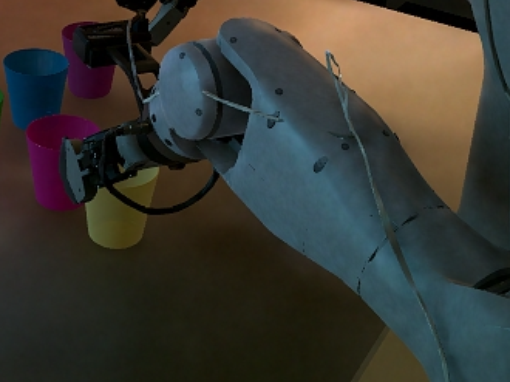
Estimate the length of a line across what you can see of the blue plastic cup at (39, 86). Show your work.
Real size: about 6.8 cm
Endpoints: (8, 92), (64, 83)
Size in the image = sqrt((64 - 8)^2 + (92 - 83)^2) = 57 px
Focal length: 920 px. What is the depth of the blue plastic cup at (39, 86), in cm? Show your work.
Depth = focal length * real size / size in the image = 920 * 6.8 / 57 = 109.8 cm
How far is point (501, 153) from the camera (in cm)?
69.6
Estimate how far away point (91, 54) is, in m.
0.82
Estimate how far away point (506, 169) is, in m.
0.69
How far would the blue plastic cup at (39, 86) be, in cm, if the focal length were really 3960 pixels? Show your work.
Depth = focal length * real size / size in the image = 3960 * 6.8 / 57 = 472.4 cm
